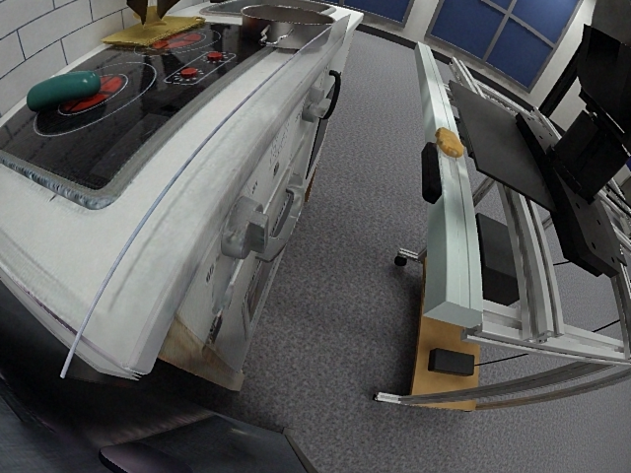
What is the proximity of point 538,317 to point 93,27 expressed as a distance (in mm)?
486

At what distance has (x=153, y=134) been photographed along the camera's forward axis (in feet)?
0.40

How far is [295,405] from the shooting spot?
1.967 ft

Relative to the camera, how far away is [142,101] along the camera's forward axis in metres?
0.14

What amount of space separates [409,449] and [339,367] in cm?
32.8

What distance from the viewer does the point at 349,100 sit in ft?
4.73

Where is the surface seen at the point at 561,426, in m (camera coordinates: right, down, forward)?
(1.024, 0.790, 0.606)

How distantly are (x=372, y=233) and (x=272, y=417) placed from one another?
2.173 feet

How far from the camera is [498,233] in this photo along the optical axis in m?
0.57

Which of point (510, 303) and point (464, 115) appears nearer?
point (464, 115)

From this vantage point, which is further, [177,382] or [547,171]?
[177,382]

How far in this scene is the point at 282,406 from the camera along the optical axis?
592 millimetres

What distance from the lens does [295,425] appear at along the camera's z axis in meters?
0.57

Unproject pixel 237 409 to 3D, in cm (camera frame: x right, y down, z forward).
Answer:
(-19.4, 42.8, 56.6)

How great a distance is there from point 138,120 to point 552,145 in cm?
33.0

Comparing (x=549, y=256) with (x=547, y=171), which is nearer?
(x=549, y=256)

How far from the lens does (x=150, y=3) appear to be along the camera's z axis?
20.3cm
